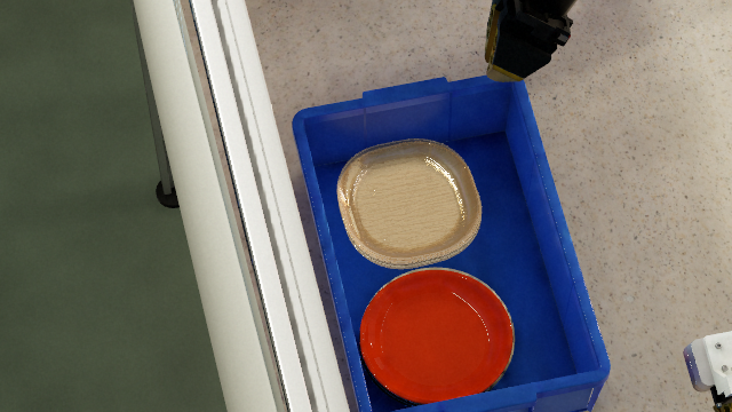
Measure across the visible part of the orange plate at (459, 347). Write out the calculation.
Actual span ≈ 15.2 cm
Opposite edges: (360, 350), (510, 320)
Span in the image = √((510 - 360)² + (350 - 320)²) = 153 px
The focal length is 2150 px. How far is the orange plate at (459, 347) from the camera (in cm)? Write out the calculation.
Depth = focal length · actual span / span in the image = 2150 · 15.2 / 153 = 213.6 cm
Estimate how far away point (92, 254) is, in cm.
309.1
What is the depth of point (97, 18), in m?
3.302
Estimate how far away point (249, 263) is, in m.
2.213
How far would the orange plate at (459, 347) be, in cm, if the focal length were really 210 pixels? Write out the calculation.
Depth = focal length · actual span / span in the image = 210 · 15.2 / 153 = 20.9 cm
